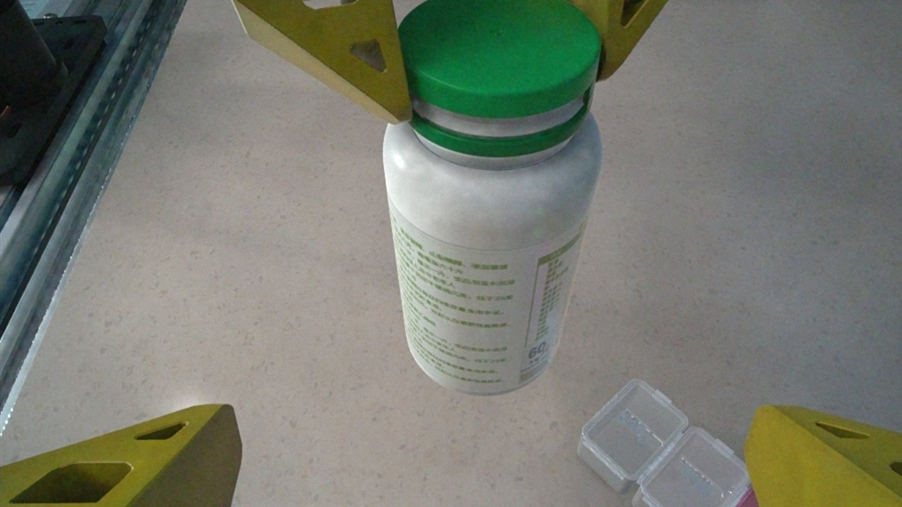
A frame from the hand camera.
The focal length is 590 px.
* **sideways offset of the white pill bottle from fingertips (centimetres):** 0.6 to the left
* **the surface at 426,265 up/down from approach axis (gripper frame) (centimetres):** 1.0 up
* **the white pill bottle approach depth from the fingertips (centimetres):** 3.1
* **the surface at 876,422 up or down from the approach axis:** down
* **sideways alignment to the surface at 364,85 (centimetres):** 2.3 to the left
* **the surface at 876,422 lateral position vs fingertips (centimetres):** 18.3 to the right
